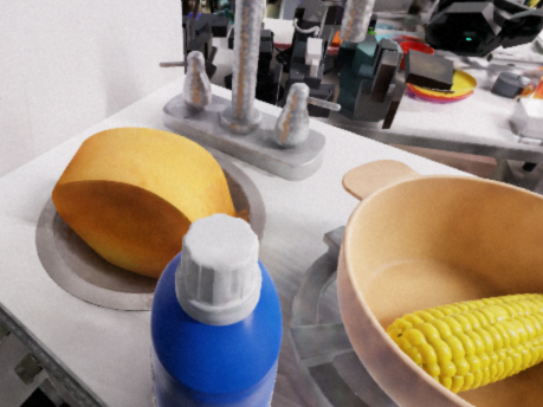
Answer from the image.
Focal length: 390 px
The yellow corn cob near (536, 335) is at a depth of 17.1 centimetres.
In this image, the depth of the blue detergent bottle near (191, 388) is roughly 10.6 centimetres.
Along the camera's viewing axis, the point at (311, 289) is 23.1 centimetres out.
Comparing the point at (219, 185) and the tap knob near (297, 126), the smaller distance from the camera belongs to the point at (219, 185).
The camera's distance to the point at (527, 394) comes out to 17.9 centimetres.
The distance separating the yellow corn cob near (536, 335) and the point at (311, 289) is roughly 10.0 centimetres.
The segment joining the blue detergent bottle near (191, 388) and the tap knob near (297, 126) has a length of 23.3 centimetres.
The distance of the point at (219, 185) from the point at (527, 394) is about 18.3 centimetres.
